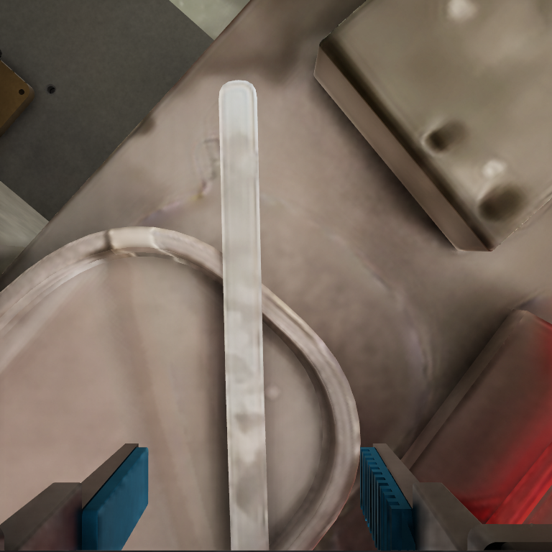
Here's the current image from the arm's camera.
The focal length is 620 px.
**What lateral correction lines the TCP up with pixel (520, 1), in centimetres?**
right 9.5 cm

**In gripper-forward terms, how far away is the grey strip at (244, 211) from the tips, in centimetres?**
3.7 cm

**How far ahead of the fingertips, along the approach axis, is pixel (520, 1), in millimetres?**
56 mm

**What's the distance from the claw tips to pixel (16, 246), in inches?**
6.3 in

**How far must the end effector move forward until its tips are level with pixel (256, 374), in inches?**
1.5 in

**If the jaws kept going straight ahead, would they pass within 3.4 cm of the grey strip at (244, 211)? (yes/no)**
no

